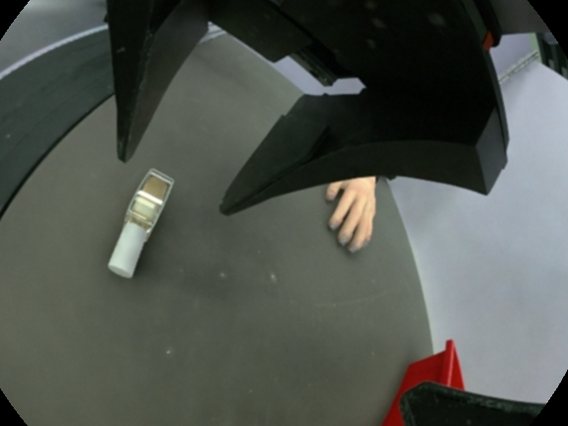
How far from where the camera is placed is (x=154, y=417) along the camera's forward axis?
74 millimetres

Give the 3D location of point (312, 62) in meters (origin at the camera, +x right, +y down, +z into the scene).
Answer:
(0.014, -0.072, 0.092)

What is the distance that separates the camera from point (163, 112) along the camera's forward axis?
191 mm

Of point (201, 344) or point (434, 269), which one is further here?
point (434, 269)

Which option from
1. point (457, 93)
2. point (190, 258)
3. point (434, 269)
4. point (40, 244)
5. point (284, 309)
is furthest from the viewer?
point (434, 269)

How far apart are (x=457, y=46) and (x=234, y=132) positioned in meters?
0.258

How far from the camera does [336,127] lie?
0.231ft

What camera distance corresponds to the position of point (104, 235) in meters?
0.109

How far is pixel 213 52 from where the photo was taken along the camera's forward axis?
13.40 inches

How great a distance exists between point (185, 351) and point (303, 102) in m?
0.157

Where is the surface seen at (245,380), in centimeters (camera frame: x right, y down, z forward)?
(-2.6, 11.5, 12.5)

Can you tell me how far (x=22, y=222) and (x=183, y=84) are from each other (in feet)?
0.778

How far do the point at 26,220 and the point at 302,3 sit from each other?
171 mm

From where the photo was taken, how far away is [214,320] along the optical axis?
136 mm

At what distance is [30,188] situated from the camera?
77mm

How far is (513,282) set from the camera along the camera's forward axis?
333mm

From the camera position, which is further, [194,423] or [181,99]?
[181,99]
